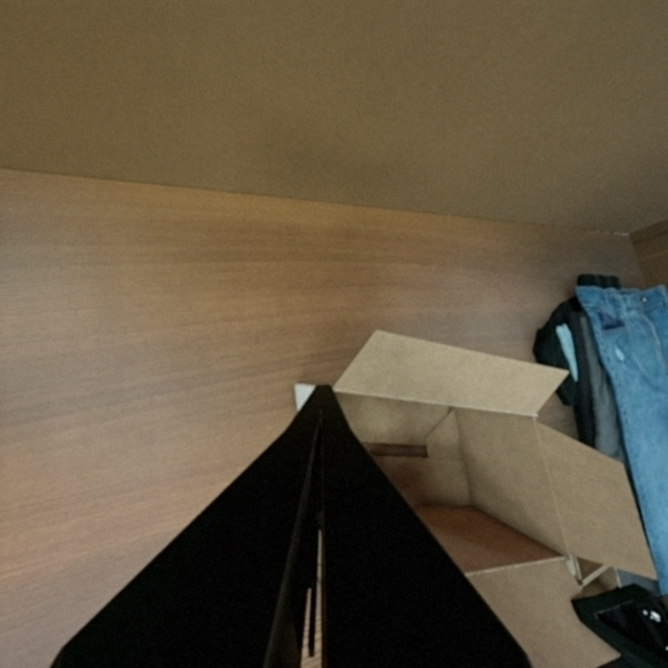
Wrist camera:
Report the depth value at the light blue cloth at [564, 333]. In inches, please.
=> 17.5 inches
depth check: the surface at [167, 70] beyond the surface at [65, 239]? Return a boolean.
=> False
Under 4.6 inches from the camera, the surface at [36, 249]? Return a boolean.
=> False
Please tell me the depth of the surface at [667, 493] as seen from the camera. In inches, please.
=> 18.0 inches
The surface at [65, 239] is how far from the surface at [481, 263]? In inches, please.
=> 23.4 inches
How far into the scene is the surface at [481, 263], counting from the camera? In inches, please.
=> 18.3 inches
